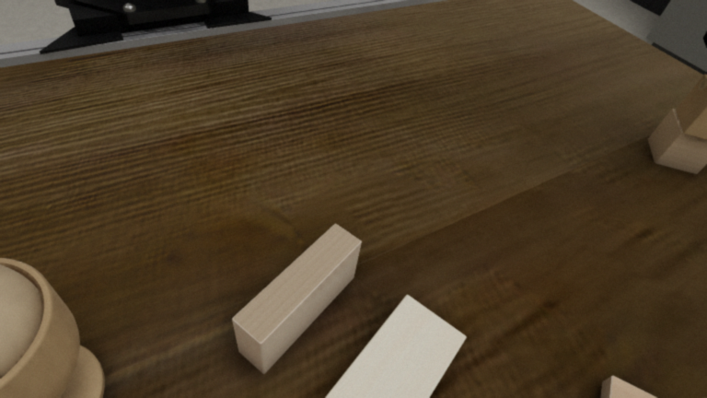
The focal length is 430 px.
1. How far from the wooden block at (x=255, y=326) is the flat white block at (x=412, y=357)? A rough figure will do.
about 6 centimetres
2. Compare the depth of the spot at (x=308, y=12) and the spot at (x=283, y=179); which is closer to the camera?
the spot at (x=283, y=179)
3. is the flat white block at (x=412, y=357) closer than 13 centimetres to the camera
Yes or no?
no
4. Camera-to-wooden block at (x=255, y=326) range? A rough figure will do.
about 15 centimetres
